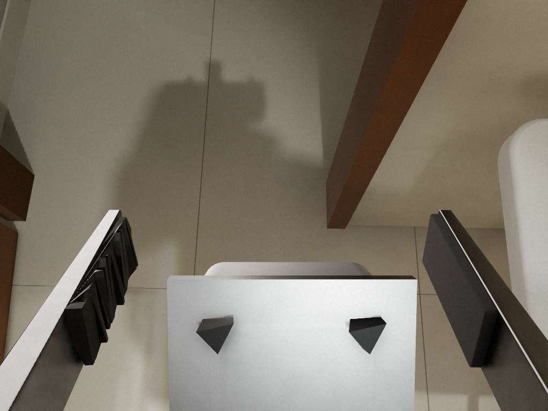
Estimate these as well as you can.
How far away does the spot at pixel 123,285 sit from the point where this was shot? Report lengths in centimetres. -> approximately 15.1 cm
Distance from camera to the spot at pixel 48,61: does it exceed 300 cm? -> no
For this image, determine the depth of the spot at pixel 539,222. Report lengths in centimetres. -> approximately 57.5 cm
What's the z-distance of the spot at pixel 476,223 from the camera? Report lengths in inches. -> approximately 51.9 in
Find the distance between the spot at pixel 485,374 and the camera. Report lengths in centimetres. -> approximately 12.5 cm
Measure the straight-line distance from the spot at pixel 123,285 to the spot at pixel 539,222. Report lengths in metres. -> approximately 0.552 m
